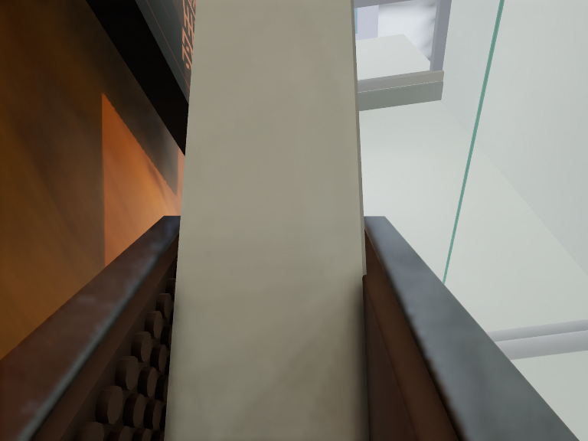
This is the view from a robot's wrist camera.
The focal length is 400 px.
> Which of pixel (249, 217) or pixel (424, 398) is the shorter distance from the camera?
Pixel (424, 398) is in front.
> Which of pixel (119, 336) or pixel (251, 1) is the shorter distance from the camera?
Pixel (119, 336) is in front.
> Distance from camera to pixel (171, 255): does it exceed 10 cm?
No.
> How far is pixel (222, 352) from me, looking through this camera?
About 5.0 cm.
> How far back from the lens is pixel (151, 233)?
That's 6.3 cm.
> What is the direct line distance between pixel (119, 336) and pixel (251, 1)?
Approximately 5.3 cm.
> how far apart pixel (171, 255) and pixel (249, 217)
roughly 1.3 cm
